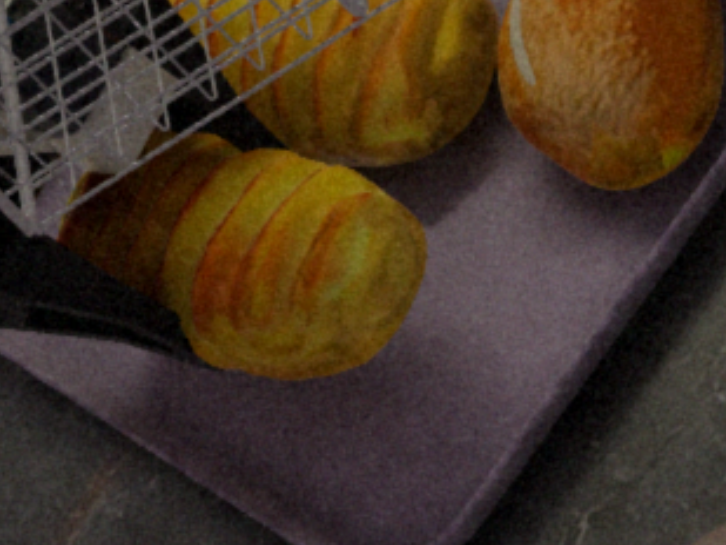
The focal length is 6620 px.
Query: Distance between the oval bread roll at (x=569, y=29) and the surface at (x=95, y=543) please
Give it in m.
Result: 0.22
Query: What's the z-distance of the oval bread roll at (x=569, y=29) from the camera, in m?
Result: 1.94
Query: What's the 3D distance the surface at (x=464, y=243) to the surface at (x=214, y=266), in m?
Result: 0.08
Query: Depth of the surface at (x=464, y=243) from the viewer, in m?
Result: 1.97
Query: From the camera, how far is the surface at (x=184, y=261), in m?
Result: 1.94
